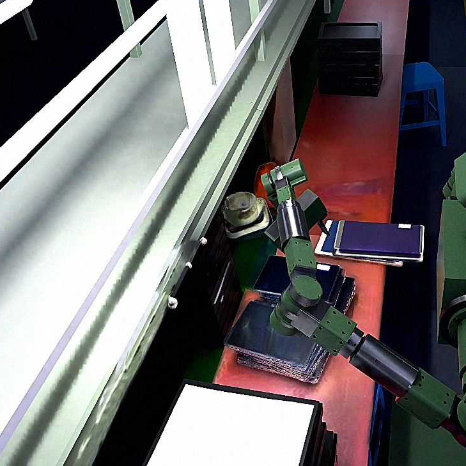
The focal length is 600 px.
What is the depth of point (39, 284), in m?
1.352
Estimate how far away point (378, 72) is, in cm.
283.1
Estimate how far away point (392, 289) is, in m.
2.824
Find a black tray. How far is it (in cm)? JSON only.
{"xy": [364, 62], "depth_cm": 280.9}
